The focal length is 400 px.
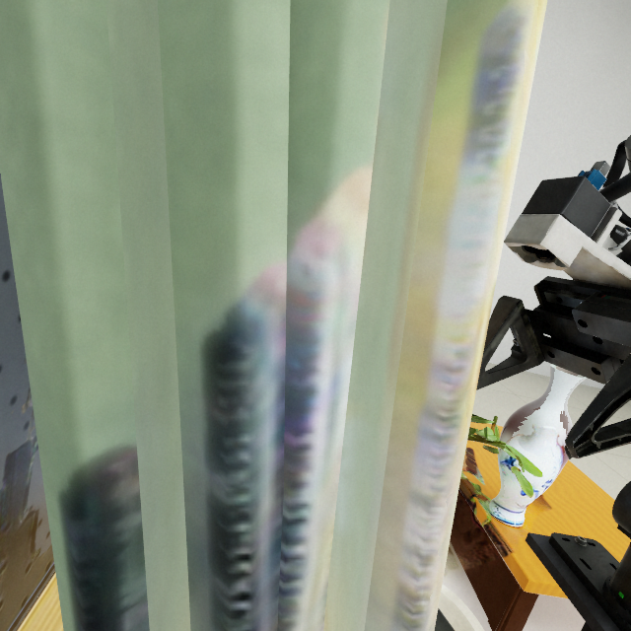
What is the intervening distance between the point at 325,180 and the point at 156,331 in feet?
0.078

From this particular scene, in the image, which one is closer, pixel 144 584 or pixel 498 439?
pixel 144 584

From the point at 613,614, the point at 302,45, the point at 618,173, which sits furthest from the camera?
the point at 613,614

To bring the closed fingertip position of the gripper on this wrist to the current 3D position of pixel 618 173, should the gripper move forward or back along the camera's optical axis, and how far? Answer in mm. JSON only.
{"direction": "forward", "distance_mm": 202}

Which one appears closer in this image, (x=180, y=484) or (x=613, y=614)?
(x=180, y=484)

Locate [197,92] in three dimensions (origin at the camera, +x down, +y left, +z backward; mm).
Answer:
(-16, 9, -29)

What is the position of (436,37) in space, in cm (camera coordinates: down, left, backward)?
(-3.2, -1.4, -4.5)

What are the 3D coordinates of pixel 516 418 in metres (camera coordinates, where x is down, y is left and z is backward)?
(0.236, -0.460, -0.914)

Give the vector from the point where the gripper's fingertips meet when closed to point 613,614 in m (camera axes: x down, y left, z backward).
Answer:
(0.235, -0.302, -0.308)

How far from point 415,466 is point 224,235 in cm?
3.9

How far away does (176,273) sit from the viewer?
1.36 inches

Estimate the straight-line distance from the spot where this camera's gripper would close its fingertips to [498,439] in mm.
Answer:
835

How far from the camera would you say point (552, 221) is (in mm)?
220

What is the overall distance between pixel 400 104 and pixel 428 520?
59 millimetres

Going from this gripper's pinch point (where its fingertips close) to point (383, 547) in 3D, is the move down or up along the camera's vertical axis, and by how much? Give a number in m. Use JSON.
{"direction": "up", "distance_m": 0.026}

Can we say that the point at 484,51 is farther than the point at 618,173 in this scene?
No

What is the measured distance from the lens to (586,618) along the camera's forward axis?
398mm

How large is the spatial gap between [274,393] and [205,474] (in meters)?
0.010

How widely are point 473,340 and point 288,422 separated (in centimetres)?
2.4

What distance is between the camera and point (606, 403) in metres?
0.212

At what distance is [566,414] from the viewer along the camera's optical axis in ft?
2.857

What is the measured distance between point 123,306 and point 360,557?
5.8cm

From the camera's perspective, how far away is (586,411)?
8.60 inches

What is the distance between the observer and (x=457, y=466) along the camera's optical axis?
0.172 feet

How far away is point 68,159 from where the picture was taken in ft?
0.095

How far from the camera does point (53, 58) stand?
0.027 meters

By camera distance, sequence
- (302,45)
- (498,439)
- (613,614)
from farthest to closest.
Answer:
(498,439)
(613,614)
(302,45)
